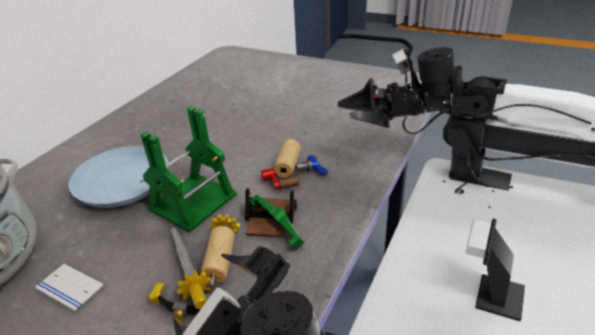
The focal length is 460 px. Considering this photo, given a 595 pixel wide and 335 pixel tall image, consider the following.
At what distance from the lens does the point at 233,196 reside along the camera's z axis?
894 millimetres

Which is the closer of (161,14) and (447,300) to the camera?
(447,300)

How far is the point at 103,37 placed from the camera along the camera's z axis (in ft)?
3.760

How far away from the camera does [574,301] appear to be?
2.124 ft

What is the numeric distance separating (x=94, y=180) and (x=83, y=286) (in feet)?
0.974

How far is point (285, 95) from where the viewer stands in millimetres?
1245

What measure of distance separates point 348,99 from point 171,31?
73.9cm

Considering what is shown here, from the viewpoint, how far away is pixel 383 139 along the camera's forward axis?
1.042m

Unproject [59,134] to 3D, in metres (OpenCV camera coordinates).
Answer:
(-0.570, -0.079, 1.093)

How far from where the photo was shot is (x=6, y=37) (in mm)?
931

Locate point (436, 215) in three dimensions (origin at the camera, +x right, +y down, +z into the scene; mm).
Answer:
(249, 86, 819)

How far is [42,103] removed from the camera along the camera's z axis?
1.036m

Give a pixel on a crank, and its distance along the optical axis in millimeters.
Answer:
(267, 176), 922 millimeters

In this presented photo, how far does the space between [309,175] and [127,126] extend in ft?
1.673

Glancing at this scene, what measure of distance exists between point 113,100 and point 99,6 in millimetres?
238

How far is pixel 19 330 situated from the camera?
0.669m

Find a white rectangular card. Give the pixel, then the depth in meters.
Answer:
(67,291), 0.718 meters

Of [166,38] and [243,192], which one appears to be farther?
[166,38]

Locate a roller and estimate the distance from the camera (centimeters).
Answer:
(291, 147), 96.0 centimeters

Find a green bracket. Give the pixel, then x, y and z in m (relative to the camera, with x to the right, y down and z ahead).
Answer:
(271, 208), at (-0.047, 0.073, 0.808)

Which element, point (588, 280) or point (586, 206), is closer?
point (588, 280)
